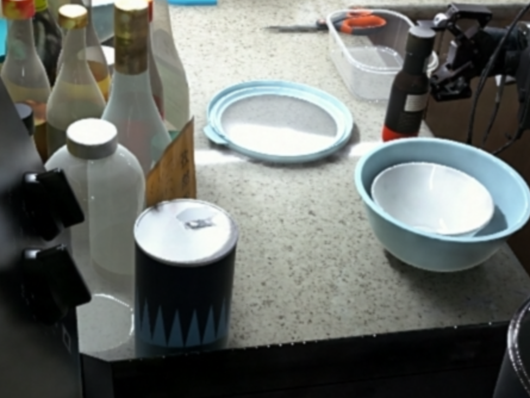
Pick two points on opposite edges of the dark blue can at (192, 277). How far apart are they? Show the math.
Physical span: about 8.2 cm
Edge pixels: (134, 278), (233, 277)
Span in pixels = sqrt((233 - 134)^2 + (278 - 277)^2) = 99 px
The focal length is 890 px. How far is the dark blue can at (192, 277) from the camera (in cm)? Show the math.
Distance = focal length * physical span / span in pixels = 890 * 8.2 / 99 = 73.7 cm
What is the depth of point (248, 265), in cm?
92.2
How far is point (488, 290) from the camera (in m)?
0.92
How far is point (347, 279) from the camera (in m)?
0.92
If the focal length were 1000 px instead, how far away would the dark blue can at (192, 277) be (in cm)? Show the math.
Distance = focal length * physical span / span in pixels = 1000 * 8.2 / 99 = 82.8 cm
